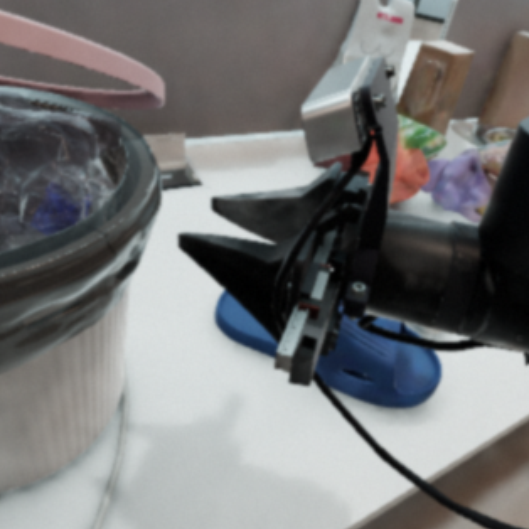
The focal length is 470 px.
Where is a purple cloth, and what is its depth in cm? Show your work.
Pixel: (455, 182)
Opposite edges: (453, 212), (478, 153)
Apparent size = sqrt((478 - 453)^2 + (212 - 153)^2) = 64 px
Actual size ≈ 11.8 cm
Depth = focal length * actual size / apparent size = 470 * 11.8 / 64 = 86.7 cm
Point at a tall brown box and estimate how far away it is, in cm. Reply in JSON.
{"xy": [528, 71], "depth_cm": 115.5}
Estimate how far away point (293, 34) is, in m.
0.877
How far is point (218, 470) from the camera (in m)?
0.436
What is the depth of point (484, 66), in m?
1.206
